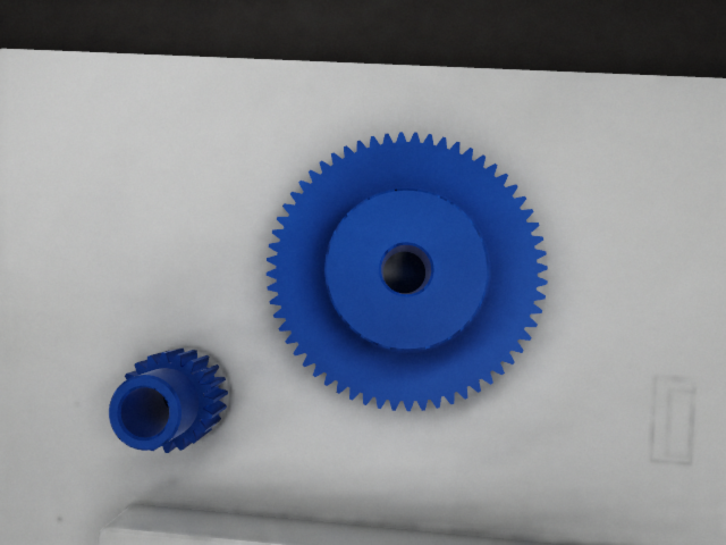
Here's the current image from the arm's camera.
The span of the blue toothed disc from edge to edge is 6.1 centimeters.
